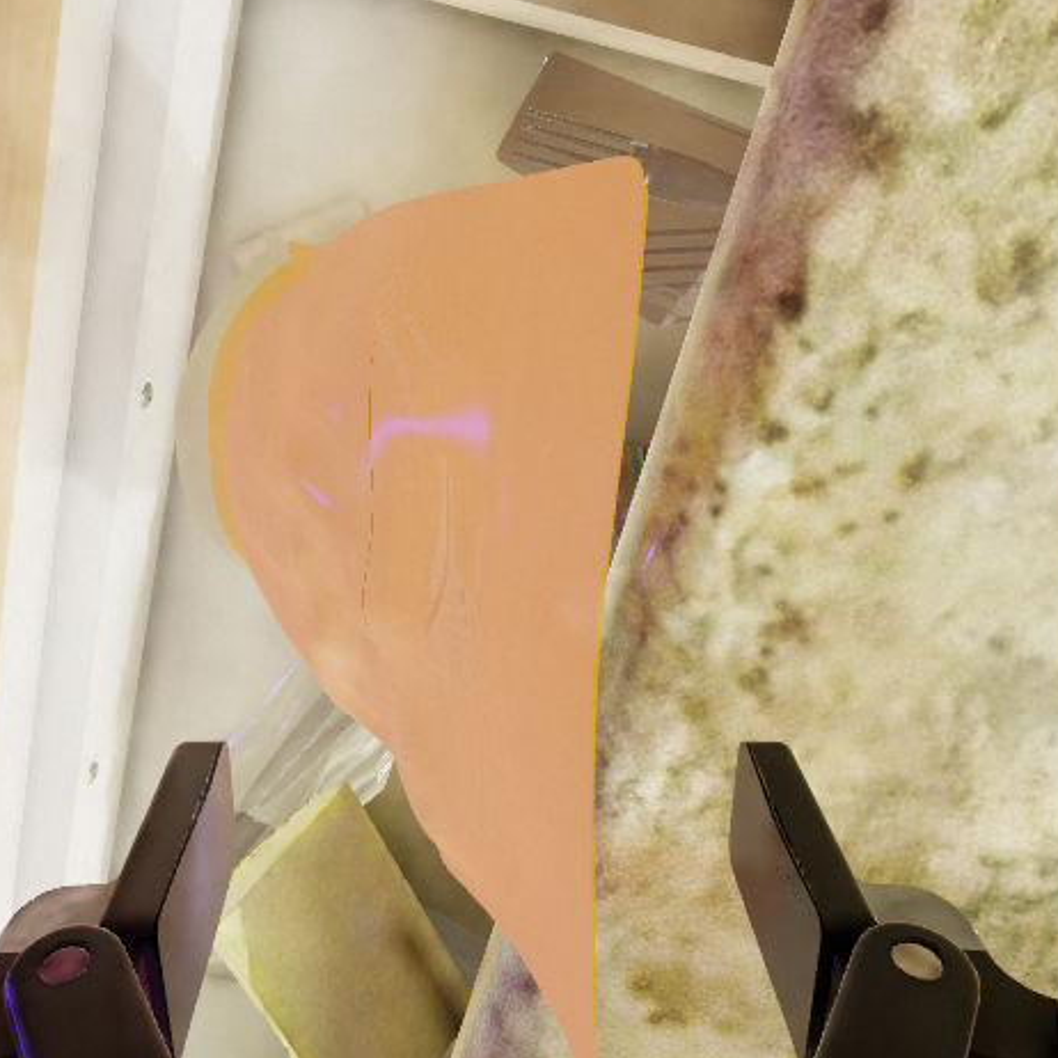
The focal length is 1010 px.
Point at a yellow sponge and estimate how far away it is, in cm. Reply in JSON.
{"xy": [303, 917], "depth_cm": 34.4}
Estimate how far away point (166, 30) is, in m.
0.248
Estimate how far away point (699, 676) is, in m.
0.222
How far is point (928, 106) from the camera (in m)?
0.182
